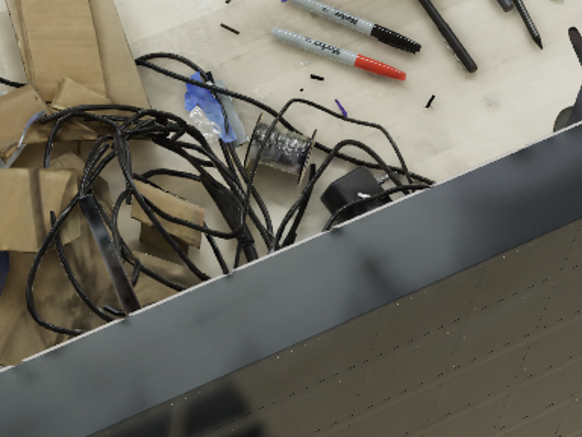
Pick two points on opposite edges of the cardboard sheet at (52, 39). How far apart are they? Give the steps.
True size ≈ 6.4 cm
Endpoints: (29, 44), (93, 32)
Size in the image = √((93 − 29)² + (44 − 32)²) = 65 px
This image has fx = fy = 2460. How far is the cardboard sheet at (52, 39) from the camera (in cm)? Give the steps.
Distance = focal length × true size / size in the image = 2460 × 6.4 / 65 = 242.2 cm
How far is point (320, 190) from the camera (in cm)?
228.3
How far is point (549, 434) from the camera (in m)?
1.748
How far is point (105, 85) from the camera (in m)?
2.288
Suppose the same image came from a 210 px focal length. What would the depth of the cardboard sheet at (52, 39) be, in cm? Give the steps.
Distance = focal length × true size / size in the image = 210 × 6.4 / 65 = 20.7 cm
